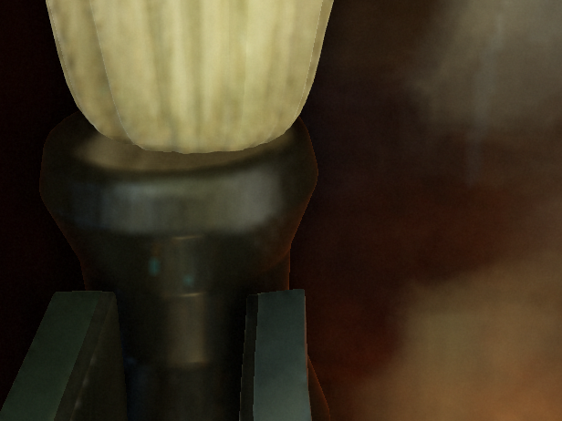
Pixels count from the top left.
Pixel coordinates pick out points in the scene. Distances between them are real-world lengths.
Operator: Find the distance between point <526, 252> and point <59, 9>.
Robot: 65mm
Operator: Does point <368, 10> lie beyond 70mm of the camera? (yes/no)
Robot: yes
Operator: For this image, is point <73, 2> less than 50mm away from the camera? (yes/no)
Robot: no
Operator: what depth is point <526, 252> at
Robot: 124mm
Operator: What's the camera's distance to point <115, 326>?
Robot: 109mm
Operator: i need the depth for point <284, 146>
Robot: 108mm
